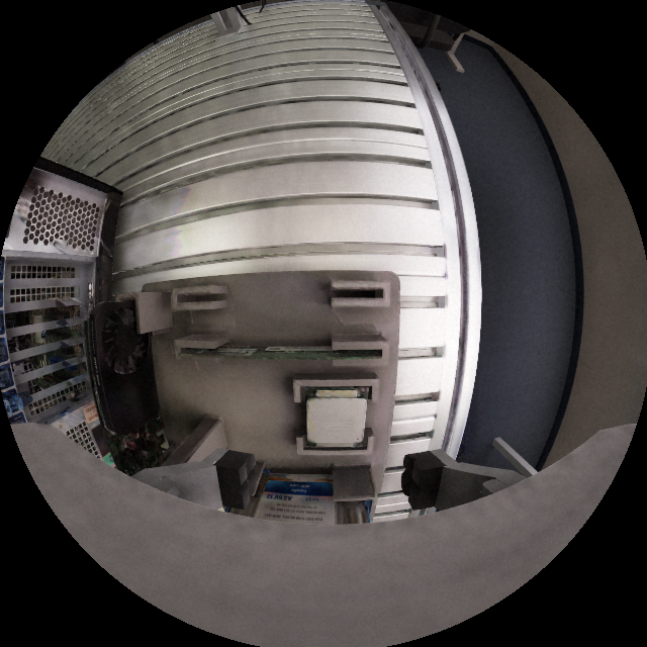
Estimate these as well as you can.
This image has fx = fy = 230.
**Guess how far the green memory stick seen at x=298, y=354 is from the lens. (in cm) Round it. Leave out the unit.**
14

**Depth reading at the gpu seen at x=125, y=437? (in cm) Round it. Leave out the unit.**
11

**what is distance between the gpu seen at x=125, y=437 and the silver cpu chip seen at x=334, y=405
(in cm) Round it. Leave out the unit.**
16

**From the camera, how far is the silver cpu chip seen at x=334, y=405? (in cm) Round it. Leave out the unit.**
15

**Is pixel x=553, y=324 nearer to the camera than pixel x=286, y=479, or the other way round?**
pixel x=286, y=479

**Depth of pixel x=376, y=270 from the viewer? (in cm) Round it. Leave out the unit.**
16

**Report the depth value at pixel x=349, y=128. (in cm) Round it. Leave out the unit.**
14

